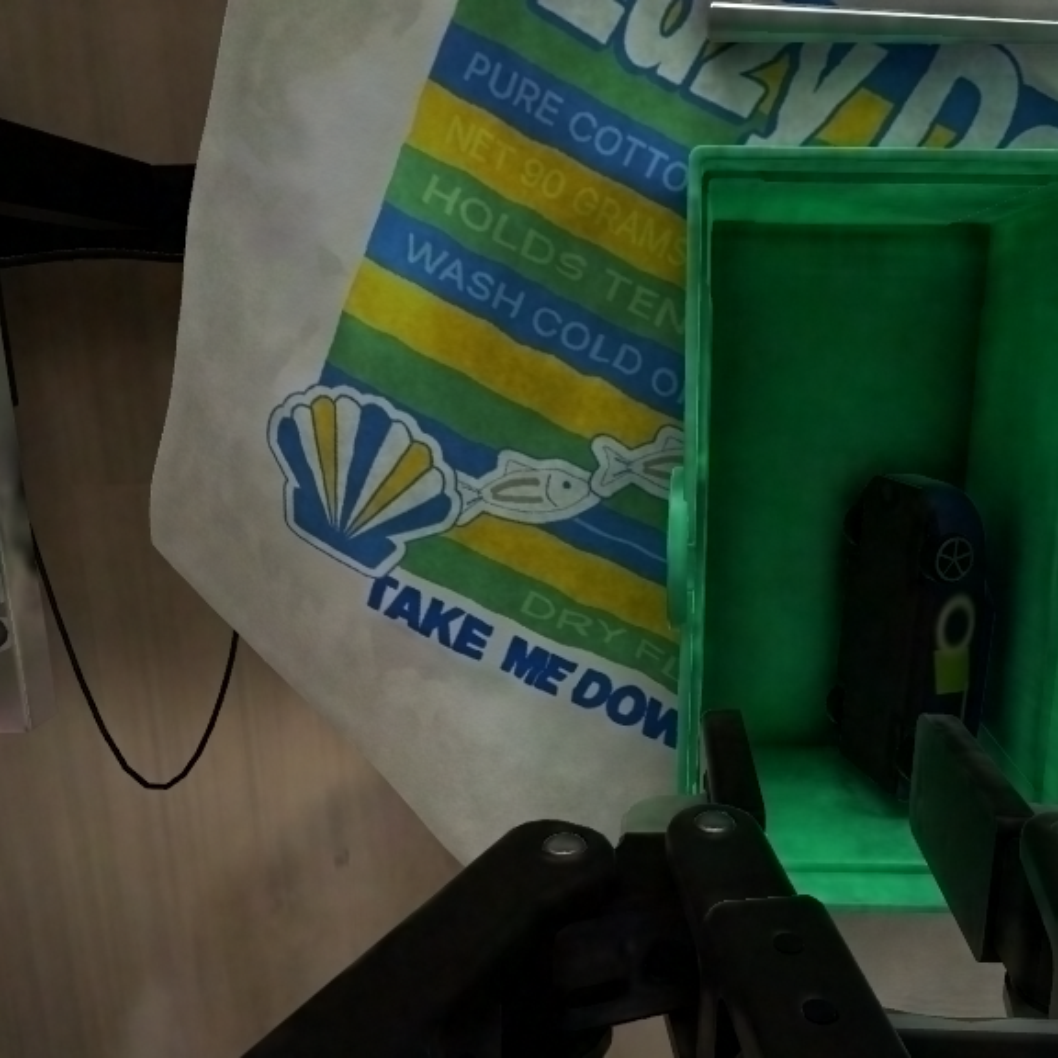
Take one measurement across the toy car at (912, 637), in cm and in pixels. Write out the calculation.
True span ~ 7.1 cm
Endpoints: (896, 798), (928, 477)
Apparent span = sqrt((928 - 896)**2 + (798 - 477)**2) = 323 px
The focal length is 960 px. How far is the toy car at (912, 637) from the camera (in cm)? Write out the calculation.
Distance from the camera = focal length * true span / apparent span = 960 * 7.1 / 323 = 21.1 cm
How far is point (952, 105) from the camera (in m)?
0.209
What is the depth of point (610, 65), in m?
0.209
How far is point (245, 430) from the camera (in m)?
0.239
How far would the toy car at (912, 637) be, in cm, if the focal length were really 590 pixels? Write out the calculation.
Distance from the camera = focal length * true span / apparent span = 590 * 7.1 / 323 = 13.0 cm
